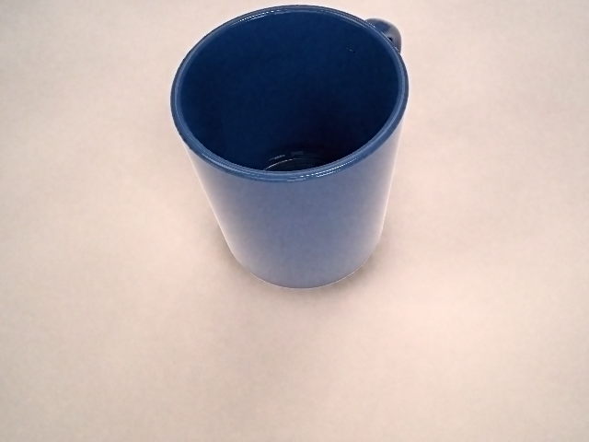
Prompt: Checking: how far is the mug at <313, 90> from my camera right now?
A: 35.1 centimetres B: 12.1 centimetres C: 20.7 centimetres
Response: C

Prompt: The surface at <314, 438> is how far from the camera?
A: 18.8 centimetres B: 26.8 centimetres C: 38.3 centimetres D: 54.7 centimetres
Response: A

Prompt: How far off is the mug at <313, 90> from the surface at <378, 318>?
A: 10.6 centimetres B: 20.3 centimetres
Response: A

Prompt: How far is the surface at <135, 102> from me, looking through this camera?
A: 28.7 centimetres B: 14.4 centimetres
Response: A

Prompt: please estimate depth for the surface at <378, 318>
A: 21.0 centimetres B: 41.5 centimetres
Response: A

Prompt: In terms of distance from the camera, by what margin does the surface at <305, 166> exceed the surface at <373, 349>?
A: 2.0 centimetres B: 0.9 centimetres C: 4.2 centimetres
Response: C

Prompt: Give the depth of the surface at <350, 43> relative to the camera.
A: 8.5 centimetres B: 2.0 centimetres C: 17.6 centimetres D: 4.1 centimetres
Response: C

